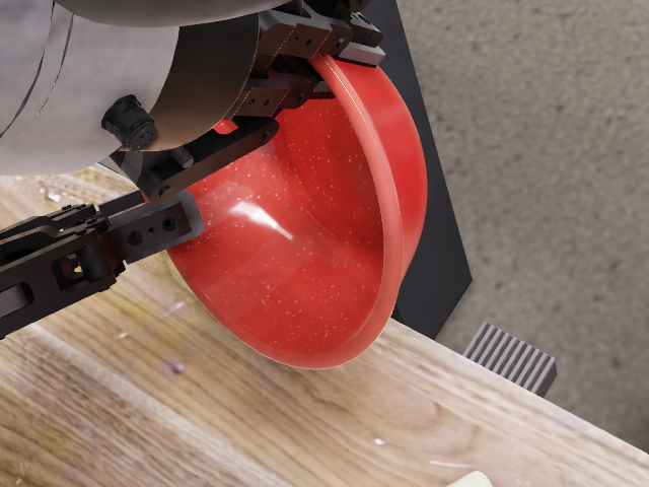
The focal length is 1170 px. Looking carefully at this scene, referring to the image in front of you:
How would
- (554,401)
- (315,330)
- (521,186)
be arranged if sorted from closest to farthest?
(315,330), (554,401), (521,186)

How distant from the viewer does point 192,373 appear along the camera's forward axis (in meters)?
0.665

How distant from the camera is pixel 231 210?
1.791 feet

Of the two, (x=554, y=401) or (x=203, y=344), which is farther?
(x=554, y=401)

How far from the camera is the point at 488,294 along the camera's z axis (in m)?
1.615

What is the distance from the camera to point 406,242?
1.438 ft

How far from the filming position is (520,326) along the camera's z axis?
1.581m

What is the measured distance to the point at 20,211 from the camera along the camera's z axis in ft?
2.465

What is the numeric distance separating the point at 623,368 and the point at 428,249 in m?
0.311

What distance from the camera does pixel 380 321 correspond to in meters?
0.447

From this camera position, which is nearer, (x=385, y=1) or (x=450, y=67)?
(x=385, y=1)

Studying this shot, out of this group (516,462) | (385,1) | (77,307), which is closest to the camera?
(516,462)

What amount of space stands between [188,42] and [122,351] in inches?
15.95

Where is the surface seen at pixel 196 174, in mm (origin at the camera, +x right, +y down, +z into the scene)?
(-45, -24, 410)

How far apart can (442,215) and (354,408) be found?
0.831m

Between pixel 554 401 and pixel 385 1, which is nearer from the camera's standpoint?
pixel 385 1

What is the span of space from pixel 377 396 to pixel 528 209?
1074 millimetres

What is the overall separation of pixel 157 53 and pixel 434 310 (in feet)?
4.235

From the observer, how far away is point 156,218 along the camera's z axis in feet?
1.648

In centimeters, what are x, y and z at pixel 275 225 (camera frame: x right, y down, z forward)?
(-2.3, -0.8, 54.7)

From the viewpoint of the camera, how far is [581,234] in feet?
5.335

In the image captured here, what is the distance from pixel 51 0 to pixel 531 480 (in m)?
0.415

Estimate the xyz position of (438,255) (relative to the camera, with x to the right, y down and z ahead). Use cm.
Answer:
(14.5, 1.5, 148.5)
